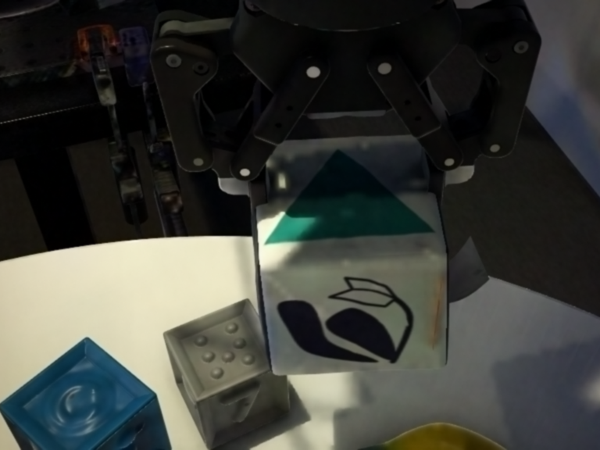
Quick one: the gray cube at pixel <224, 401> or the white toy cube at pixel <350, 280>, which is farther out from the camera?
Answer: the gray cube
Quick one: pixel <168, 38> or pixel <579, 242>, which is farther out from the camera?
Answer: pixel <579, 242>
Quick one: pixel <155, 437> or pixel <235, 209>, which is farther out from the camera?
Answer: pixel <235, 209>
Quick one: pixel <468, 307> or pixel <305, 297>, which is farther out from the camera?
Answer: pixel <468, 307>
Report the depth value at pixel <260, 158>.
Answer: about 33.9 centimeters
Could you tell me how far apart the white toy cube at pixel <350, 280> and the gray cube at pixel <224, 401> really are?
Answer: about 17.7 centimeters
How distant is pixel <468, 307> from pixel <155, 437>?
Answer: about 23.9 centimeters
